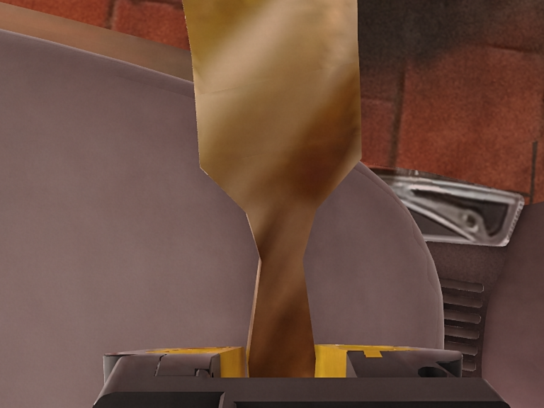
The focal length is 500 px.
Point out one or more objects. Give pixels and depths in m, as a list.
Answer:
- brush (270,113): 0.154 m

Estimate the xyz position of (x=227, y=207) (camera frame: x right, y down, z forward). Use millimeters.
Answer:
(-20, 2, 217)

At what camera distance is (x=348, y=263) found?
221mm

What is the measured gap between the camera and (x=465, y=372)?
64.9cm

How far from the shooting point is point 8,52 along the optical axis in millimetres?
239

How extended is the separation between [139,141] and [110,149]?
1.3cm

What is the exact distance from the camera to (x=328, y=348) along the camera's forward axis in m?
0.138

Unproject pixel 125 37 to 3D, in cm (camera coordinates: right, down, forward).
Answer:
(-10.3, -11.7, 35.2)

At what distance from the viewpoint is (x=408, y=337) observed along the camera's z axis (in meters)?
0.226

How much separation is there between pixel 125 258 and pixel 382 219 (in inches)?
4.60

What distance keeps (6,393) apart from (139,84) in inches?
5.72

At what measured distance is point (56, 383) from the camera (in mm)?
204

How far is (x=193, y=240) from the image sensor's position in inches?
8.39

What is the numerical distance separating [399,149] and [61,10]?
0.747 metres

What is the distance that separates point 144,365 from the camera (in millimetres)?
95

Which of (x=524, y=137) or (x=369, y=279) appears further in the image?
(x=524, y=137)

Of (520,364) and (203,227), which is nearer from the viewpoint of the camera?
(203,227)

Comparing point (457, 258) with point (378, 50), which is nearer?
point (457, 258)
